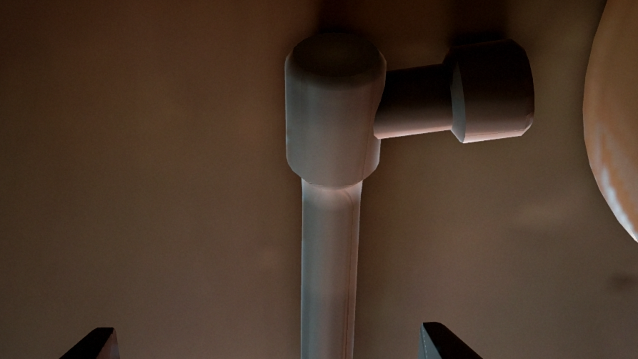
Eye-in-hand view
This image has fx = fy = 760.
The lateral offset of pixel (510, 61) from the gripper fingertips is 3.7 cm right.
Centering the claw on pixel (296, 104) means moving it 0.4 cm right and 3.3 cm up.
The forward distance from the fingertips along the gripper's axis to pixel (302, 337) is 3.4 cm.
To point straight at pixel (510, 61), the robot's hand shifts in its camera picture up.
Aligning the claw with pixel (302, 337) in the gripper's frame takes 0.7 cm right and 2.6 cm down.
